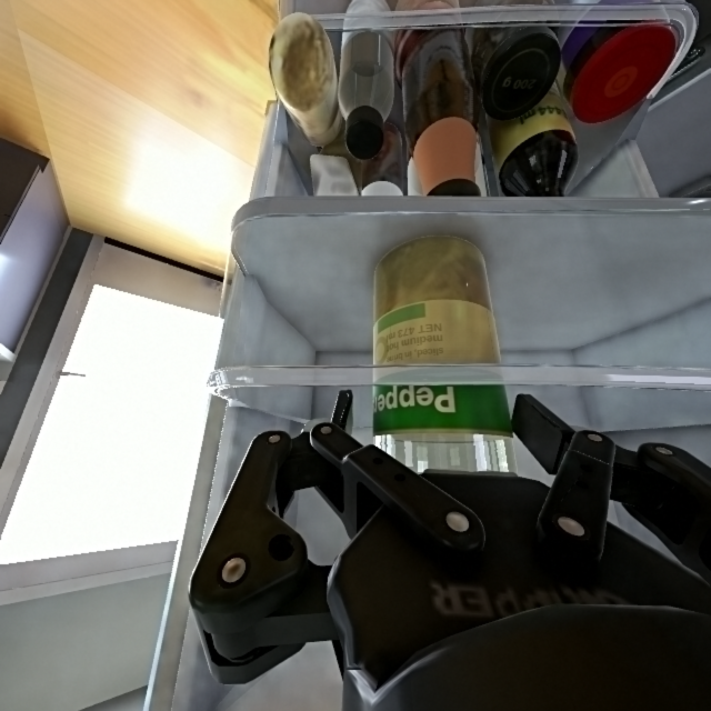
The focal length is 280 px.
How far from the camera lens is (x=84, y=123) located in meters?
1.22

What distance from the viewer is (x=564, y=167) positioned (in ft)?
0.81

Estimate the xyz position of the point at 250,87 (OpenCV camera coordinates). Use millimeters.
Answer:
(-403, -1029, 1080)

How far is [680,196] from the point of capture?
0.47 m

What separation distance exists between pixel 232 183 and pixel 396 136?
147.1cm

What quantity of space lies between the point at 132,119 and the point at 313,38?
5.118 feet

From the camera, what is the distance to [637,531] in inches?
9.78

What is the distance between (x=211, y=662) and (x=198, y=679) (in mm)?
159

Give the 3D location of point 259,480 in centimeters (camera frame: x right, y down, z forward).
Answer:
(-2.8, 3.7, 8.3)

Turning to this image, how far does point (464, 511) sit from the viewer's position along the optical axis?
67 mm

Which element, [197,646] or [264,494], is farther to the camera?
[197,646]

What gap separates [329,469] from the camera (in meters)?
0.11

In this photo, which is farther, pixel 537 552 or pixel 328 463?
pixel 328 463

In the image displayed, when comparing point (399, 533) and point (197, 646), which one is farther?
point (197, 646)

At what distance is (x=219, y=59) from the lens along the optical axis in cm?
100.5

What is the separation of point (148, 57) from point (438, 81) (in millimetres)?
1427

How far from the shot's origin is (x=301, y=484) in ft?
0.35
